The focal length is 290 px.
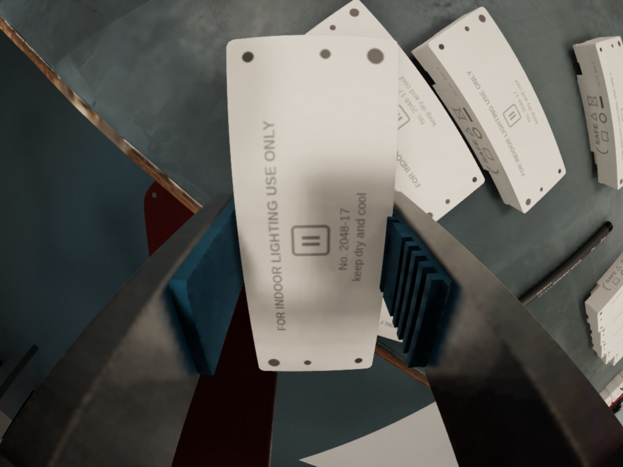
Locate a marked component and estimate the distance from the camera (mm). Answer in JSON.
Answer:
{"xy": [616, 334], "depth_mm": 176}

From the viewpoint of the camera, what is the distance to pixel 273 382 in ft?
1.052

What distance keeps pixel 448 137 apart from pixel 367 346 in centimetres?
8.7

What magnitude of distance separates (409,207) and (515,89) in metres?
0.092

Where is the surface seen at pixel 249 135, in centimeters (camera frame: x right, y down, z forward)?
(-1.4, -2.1, 6.0)

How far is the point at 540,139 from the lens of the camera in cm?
10.5

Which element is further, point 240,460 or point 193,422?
point 193,422

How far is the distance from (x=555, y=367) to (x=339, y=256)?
0.055 meters

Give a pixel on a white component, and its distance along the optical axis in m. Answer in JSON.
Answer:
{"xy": [488, 106], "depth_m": 0.101}

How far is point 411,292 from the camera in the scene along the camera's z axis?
0.052 metres

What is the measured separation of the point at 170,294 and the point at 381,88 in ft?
0.186

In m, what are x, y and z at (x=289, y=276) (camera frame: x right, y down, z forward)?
(-0.006, 0.011, 0.074)

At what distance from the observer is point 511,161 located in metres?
0.110

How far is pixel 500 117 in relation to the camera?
102 mm

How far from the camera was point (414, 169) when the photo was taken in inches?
4.42

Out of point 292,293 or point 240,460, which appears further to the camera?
point 240,460

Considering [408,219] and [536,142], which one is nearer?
[408,219]

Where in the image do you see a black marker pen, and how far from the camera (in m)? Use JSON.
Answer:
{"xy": [605, 228], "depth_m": 0.145}

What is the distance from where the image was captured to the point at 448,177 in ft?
0.373

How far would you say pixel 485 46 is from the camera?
0.295 feet
